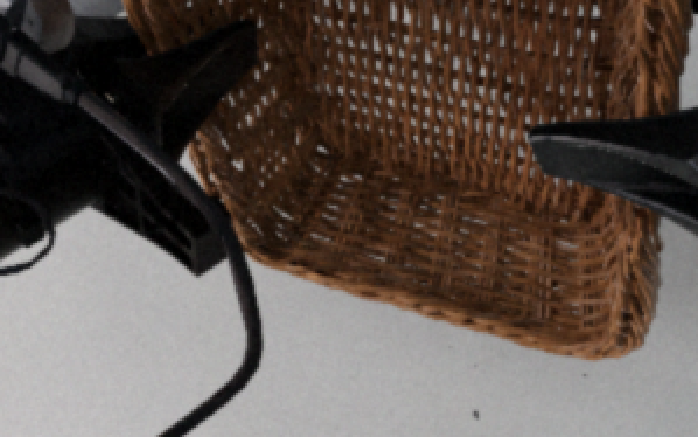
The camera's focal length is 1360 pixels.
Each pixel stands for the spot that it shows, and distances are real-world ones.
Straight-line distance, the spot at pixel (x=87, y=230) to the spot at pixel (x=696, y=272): 384 mm.
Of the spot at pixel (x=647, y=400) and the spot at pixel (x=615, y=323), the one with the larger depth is the spot at pixel (x=647, y=400).
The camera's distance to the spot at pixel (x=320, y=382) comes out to 759 mm.
